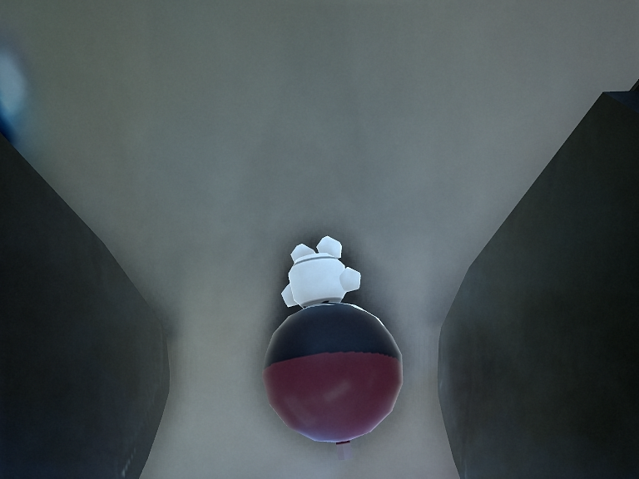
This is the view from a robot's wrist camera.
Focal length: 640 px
For alignment with the spot at pixel x=316, y=264, how should the TCP move sideways and vertically in the tool frame, in centimeters?
=> Right 0.3 cm; up 0.4 cm
What is the Euclidean distance from the gripper fingertips to the spot at pixel x=344, y=274, in centimeters?
=> 1.0 cm
For the spot at pixel x=300, y=279, give the up-or-down offset from the gripper's boresight in the wrist image. Use centimeters.
=> Up 0.2 cm
